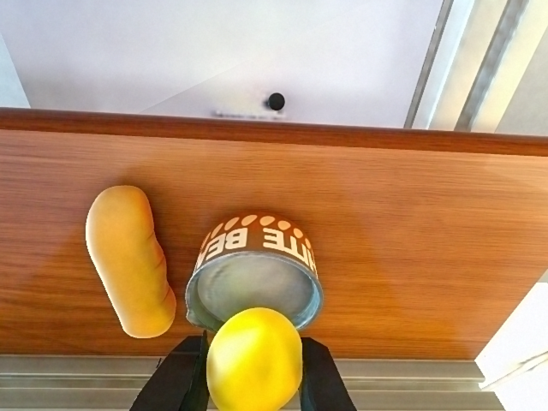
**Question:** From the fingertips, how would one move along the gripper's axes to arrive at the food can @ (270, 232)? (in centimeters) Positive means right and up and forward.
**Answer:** (0.6, 4.8, 2.4)

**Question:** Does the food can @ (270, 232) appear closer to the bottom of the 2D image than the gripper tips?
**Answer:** no

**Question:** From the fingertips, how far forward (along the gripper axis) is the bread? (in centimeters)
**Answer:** 0.8

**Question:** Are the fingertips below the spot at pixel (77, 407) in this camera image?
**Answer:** no

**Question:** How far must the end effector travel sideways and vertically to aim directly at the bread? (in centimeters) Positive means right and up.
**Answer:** (-5.6, 4.8)

